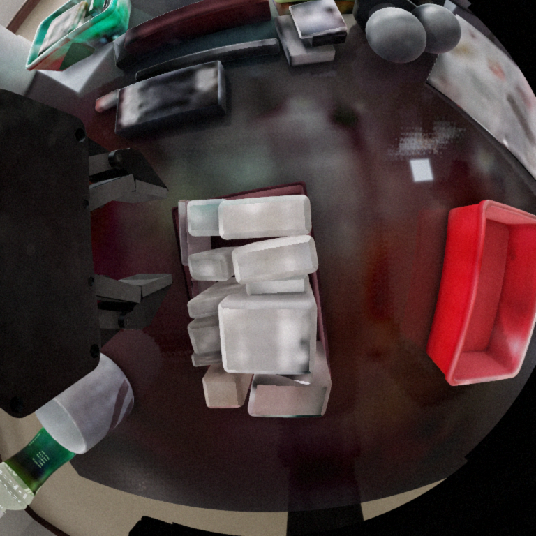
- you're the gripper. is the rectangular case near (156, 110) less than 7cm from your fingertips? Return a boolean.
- false
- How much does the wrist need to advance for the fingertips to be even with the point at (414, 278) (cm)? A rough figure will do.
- 6cm or so.
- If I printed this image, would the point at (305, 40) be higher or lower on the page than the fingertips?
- The point at (305, 40) is higher in the image.
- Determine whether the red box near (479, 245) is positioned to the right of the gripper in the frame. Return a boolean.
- true
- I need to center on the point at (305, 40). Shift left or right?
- Right, I think.
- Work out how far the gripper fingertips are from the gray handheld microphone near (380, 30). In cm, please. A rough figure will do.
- It measures 24cm.
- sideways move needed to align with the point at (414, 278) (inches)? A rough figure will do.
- Approximately 8in to the right.
